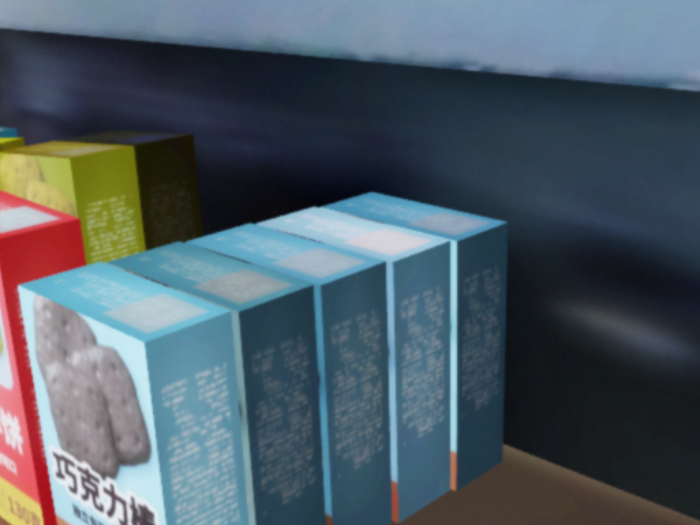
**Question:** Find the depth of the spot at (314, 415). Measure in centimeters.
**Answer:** 42.2 cm

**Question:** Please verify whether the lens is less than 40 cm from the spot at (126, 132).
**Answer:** No

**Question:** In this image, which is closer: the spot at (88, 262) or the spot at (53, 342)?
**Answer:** The spot at (53, 342)

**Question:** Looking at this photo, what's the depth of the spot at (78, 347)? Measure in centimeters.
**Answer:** 39.1 cm

